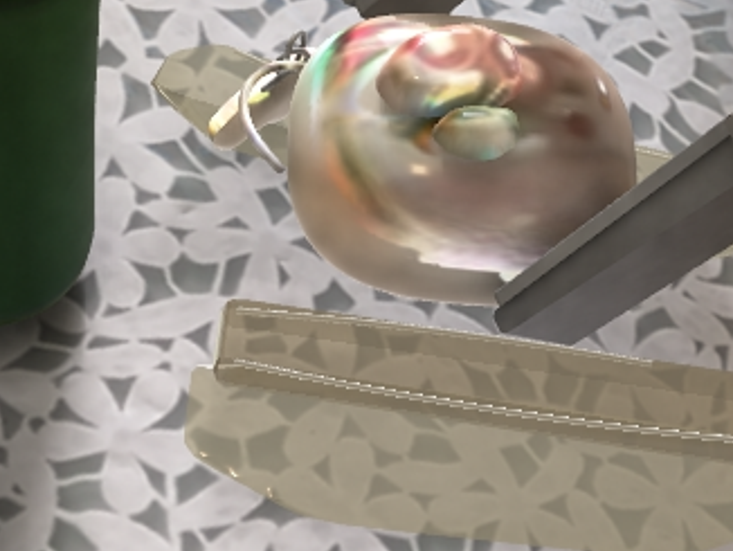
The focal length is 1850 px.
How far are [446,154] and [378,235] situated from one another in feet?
0.06

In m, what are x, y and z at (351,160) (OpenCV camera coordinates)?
(-0.002, -0.018, 0.296)

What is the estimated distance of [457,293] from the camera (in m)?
0.30

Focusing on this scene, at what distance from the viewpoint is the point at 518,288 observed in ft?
0.96

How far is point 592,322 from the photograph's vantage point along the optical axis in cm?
29.9

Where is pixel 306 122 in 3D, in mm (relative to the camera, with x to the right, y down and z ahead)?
(-10, -25, 303)

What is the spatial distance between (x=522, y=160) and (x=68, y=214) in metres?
0.11

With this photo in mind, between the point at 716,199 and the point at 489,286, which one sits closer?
the point at 716,199

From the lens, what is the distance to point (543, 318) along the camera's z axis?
290mm

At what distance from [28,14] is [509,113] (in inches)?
3.34

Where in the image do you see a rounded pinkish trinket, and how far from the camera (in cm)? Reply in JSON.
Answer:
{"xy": [450, 124], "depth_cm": 29.4}

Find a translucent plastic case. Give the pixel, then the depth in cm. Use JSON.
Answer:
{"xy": [623, 441], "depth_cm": 40.9}

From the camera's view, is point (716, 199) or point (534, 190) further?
point (534, 190)

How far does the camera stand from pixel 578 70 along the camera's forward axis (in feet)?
1.02

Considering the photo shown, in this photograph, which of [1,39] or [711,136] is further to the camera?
[1,39]

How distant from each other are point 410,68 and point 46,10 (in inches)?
2.61

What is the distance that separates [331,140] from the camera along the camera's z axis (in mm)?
298

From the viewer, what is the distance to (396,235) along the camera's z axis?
0.961ft

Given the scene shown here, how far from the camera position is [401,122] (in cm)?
29.7
